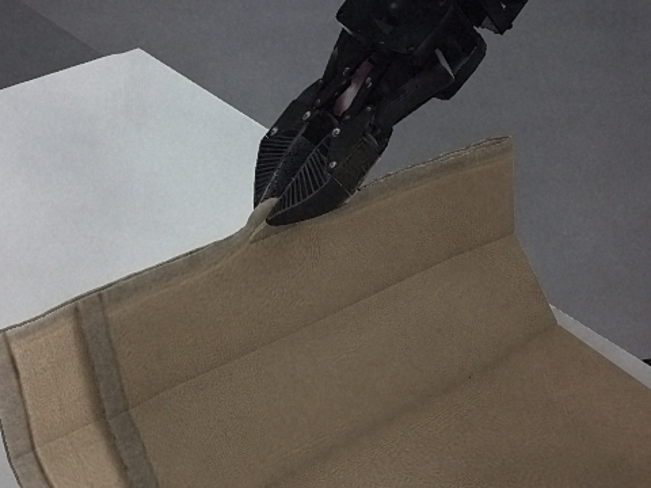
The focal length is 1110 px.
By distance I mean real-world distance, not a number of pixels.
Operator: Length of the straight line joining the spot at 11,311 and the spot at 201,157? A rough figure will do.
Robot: They're about 27 cm apart.
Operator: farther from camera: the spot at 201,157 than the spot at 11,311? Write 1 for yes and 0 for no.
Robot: 1
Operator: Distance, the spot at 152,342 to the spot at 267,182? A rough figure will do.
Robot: 12 cm
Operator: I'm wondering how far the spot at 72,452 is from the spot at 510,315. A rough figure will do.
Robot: Roughly 35 cm in a straight line.
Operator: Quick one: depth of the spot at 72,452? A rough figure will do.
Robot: Roughly 67 cm.
